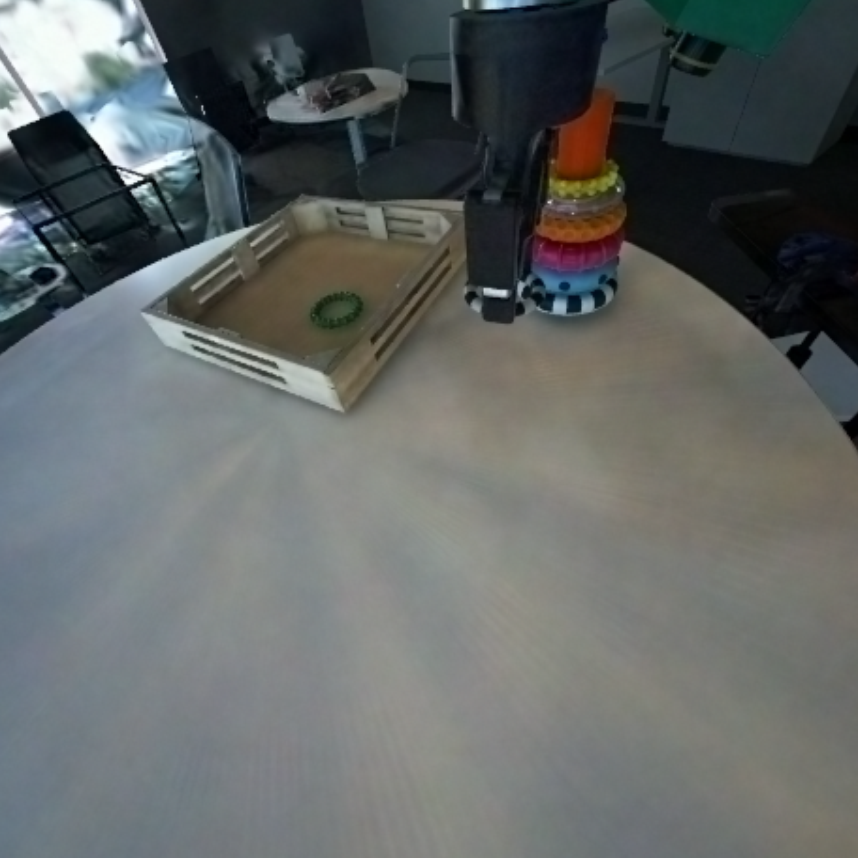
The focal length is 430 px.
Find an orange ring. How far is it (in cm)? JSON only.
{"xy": [584, 226], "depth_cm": 38.5}
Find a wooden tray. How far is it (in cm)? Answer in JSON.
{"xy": [234, 322], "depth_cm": 53.4}
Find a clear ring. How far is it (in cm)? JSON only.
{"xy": [586, 200], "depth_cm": 37.0}
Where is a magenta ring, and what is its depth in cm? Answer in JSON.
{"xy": [563, 251], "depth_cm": 40.3}
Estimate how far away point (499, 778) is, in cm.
21.9
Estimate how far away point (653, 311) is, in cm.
43.9
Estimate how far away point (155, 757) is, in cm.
24.7
